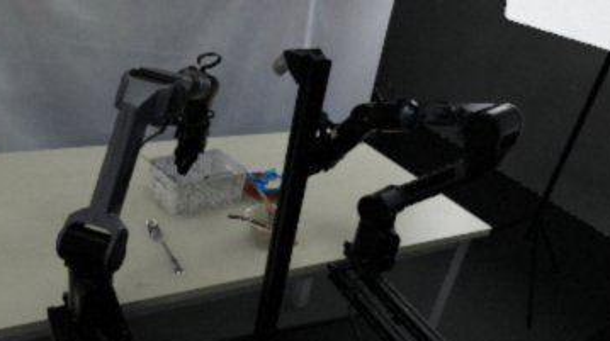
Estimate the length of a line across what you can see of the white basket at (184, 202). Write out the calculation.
Real size ≈ 23.9 cm
Edges: (149, 188), (246, 174)
Size in the image = √((246 - 149)² + (188 - 174)²) = 98 px
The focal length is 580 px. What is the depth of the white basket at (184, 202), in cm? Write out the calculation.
Depth = focal length × real size / size in the image = 580 × 23.9 / 98 = 141.4 cm
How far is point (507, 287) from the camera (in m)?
2.720
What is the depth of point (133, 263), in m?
1.194
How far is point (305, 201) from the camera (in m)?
1.536
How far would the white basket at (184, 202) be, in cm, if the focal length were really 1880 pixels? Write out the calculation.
Depth = focal length × real size / size in the image = 1880 × 23.9 / 98 = 458.5 cm
